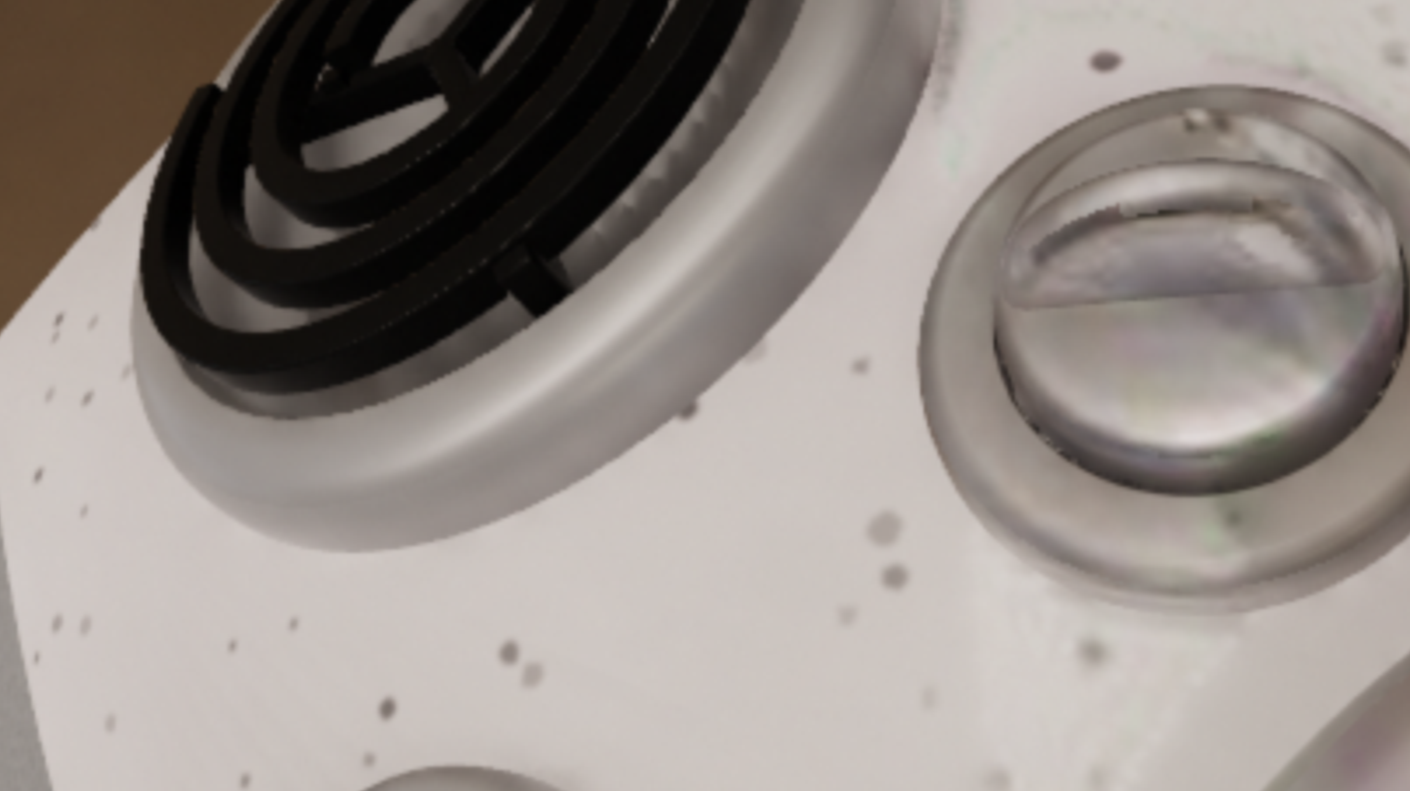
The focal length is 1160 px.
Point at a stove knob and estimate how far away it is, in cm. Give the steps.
Location: (1177, 320)
Edges: (991, 301), (1403, 301)
Size in pixels = 1403 - 991 = 412 px
True size ≈ 3.5 cm
Depth = focal length × true size / size in pixels = 1160 × 3.5 / 412 = 9.9 cm
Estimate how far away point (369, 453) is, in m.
0.118
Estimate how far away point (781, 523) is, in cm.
10.9
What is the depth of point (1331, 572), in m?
0.085
